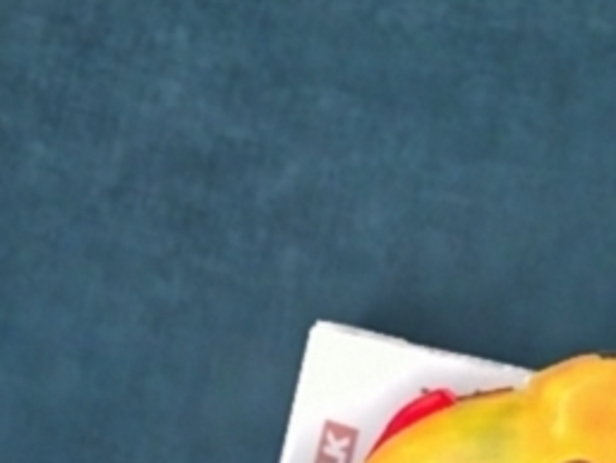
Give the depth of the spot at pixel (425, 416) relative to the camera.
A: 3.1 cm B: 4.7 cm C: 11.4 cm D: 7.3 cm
C

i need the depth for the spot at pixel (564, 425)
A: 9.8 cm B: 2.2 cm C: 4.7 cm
A

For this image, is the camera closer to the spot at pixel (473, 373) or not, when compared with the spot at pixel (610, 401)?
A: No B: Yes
A

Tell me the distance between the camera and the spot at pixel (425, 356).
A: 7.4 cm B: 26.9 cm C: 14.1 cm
C

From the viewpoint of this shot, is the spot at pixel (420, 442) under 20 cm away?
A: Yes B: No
A

